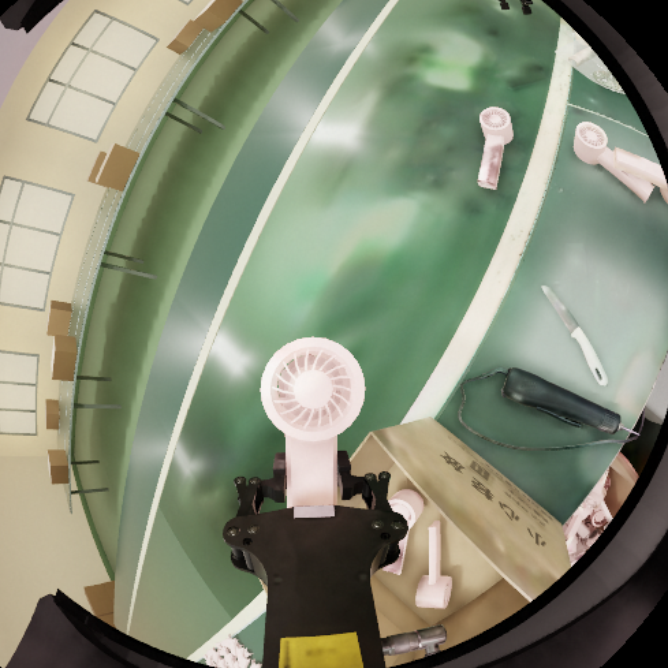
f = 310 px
- What's nearer the camera in this picture, the black screwdriver cord at x=493, y=372 or the fan housing at x=338, y=400?
= fan housing
- What's nearer the camera in this picture, the spot at pixel x=395, y=324 or the black electric screwdriver at x=527, y=392?
= black electric screwdriver at x=527, y=392
- What's nearer the camera in this picture, the spot at pixel x=466, y=592 or the spot at pixel x=374, y=615?
= spot at pixel x=374, y=615
